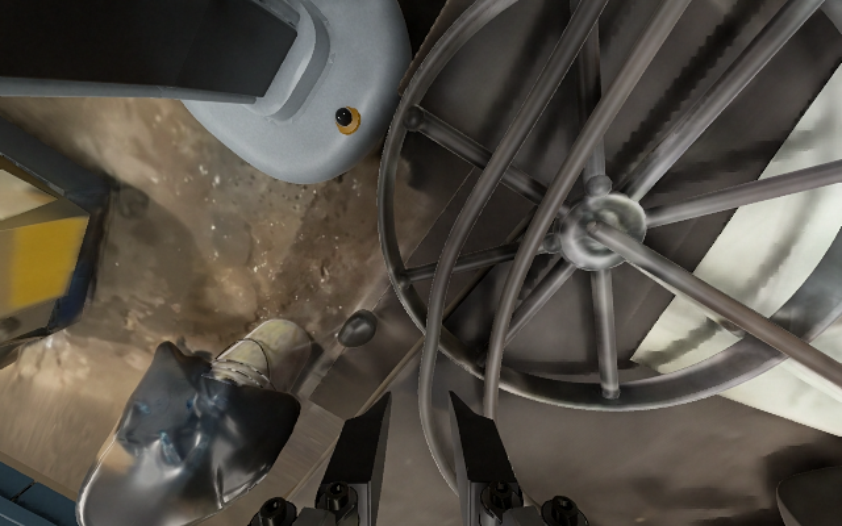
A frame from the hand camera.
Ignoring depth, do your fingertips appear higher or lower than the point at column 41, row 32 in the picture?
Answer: Lower.
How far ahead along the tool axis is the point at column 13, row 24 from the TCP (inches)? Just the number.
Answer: 4.0
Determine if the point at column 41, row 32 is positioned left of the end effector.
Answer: Yes.
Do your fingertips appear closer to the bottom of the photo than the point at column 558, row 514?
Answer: No.
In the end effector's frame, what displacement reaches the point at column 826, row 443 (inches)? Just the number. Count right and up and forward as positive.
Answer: [+7.7, -1.0, +0.2]
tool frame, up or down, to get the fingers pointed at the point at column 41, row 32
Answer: up
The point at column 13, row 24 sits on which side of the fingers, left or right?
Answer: left
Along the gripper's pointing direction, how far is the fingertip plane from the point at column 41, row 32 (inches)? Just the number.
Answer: 4.8
